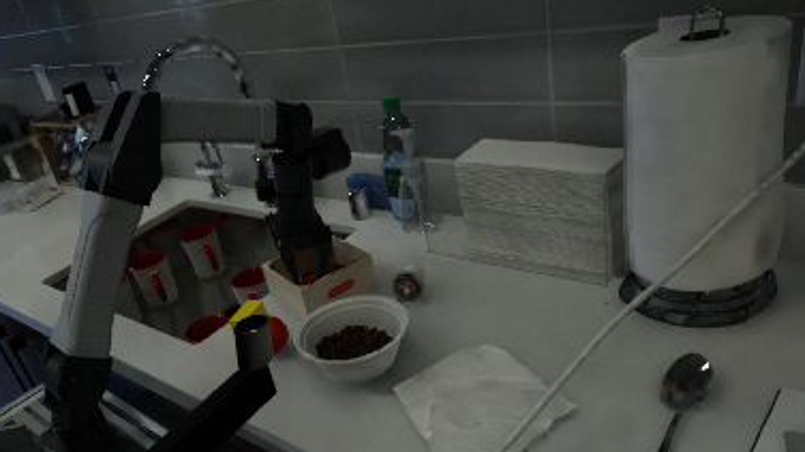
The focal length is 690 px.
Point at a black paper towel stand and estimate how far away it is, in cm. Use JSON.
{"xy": [707, 313], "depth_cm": 81.4}
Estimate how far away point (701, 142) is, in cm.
72.7
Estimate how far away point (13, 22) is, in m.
2.03
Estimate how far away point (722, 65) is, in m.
0.69
